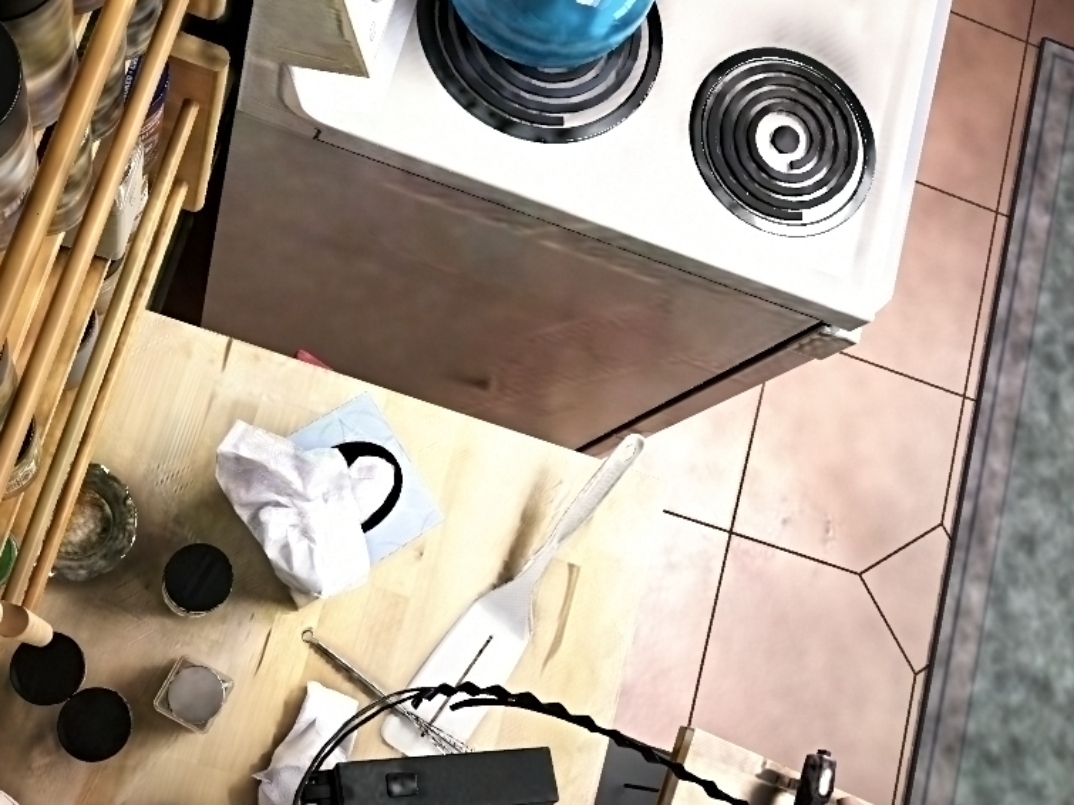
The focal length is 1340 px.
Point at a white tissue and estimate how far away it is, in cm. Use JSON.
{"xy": [322, 508], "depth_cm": 95.4}
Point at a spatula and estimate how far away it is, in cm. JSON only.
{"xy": [508, 633], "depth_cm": 110.4}
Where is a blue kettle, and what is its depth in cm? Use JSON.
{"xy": [525, 3], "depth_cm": 113.1}
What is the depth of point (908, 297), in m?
2.342
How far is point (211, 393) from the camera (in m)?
1.096
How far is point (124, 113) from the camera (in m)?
0.578
